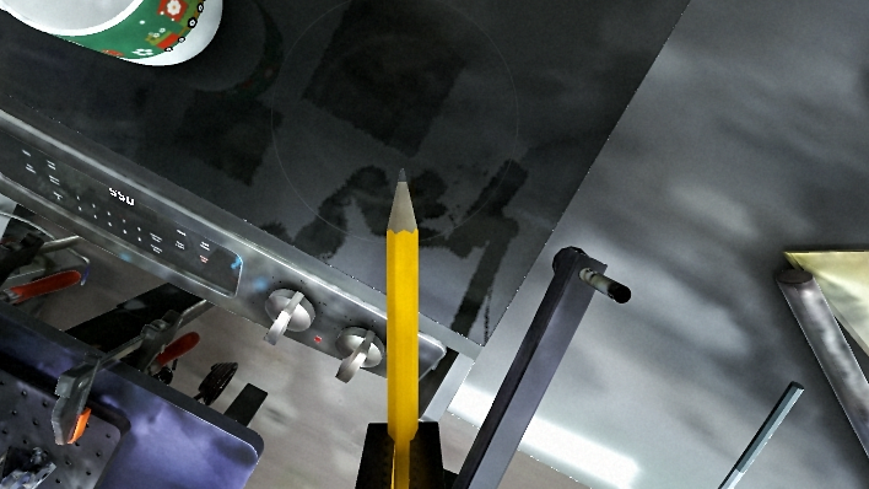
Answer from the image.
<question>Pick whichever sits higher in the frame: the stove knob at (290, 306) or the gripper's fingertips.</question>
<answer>The stove knob at (290, 306)</answer>
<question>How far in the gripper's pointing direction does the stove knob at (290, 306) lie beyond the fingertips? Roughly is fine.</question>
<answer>About 20cm</answer>
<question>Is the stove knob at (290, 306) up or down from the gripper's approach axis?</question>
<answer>Down</answer>
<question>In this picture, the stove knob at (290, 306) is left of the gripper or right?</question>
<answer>Left</answer>
